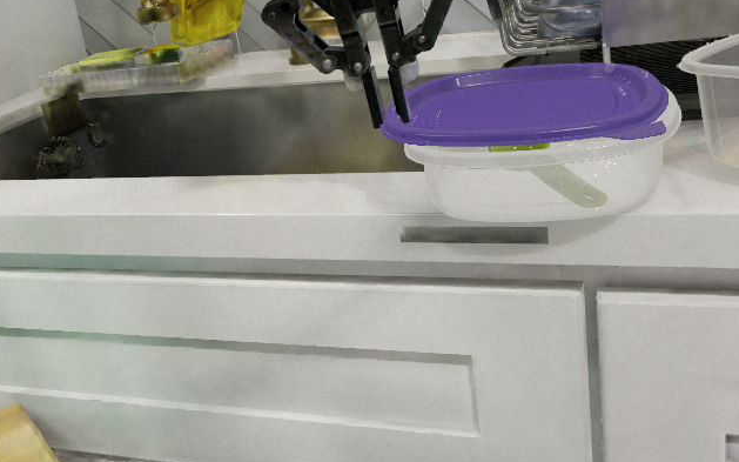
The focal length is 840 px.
Q: How far away from the viewer does the sponge tray at (200, 62) sit?
A: about 1158 millimeters
Q: Does the gold faucet at (155, 5) lie farther from the camera than the steel wool at (65, 151)?
A: nope
Q: How far is the purple lid at (475, 116) from where the picture was taken?
A: about 541 millimeters
Q: How far away does the spot at (351, 140) sit from the point where this was shot?
A: about 1097 millimeters
Q: camera distance: the spot at (12, 88) less than the spot at (355, 219)?
A: nope
Q: If I'm looking through this camera, how far away is the spot at (237, 381)?
A: about 699 millimeters
Q: What is the depth value of the spot at (336, 266)?
A: about 638 millimeters
